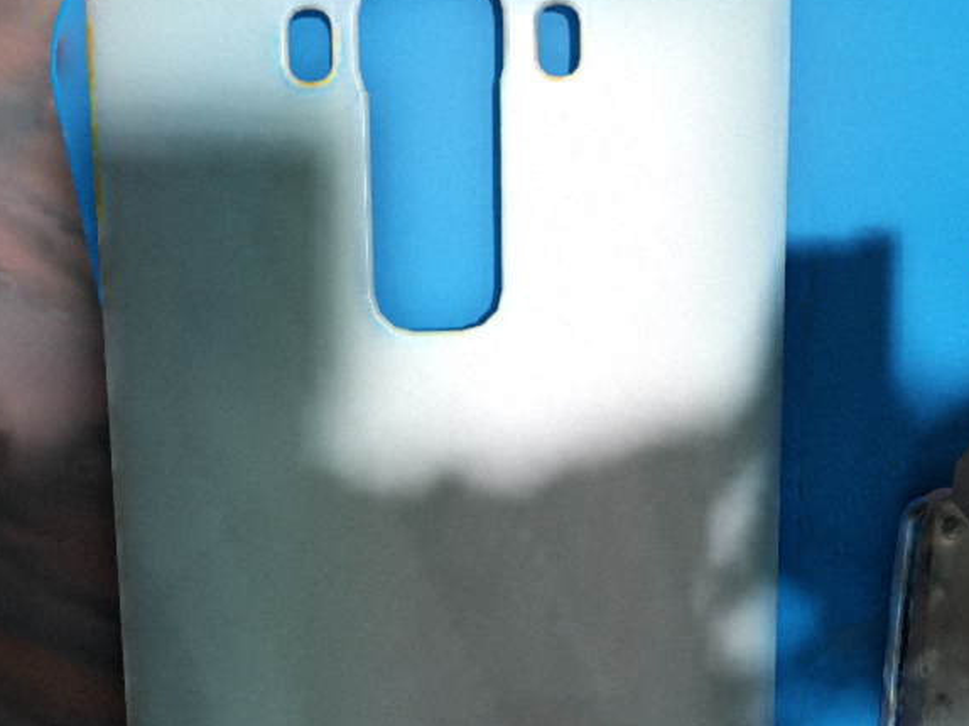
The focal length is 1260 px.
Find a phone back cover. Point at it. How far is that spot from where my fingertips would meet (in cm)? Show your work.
Where the fingertips would meet: at (439, 314), depth ~ 10.9 cm
Phone back cover: at (471, 576), depth ~ 13.0 cm
Ahead = object depth - fingertip depth = 13.0 - 10.9 = 2.1 cm
Right of the fingertips ~ 0.4 cm
Down from the fingertips ~ 2.6 cm
Total distance = sqrt(ahead**2 + right**2 + down**2) = sqrt(2.1**2 + 0.4**2 + 2.6**2) = 3.4 cm
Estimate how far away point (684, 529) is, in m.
0.131
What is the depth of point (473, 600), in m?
0.131
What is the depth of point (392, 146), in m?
0.129
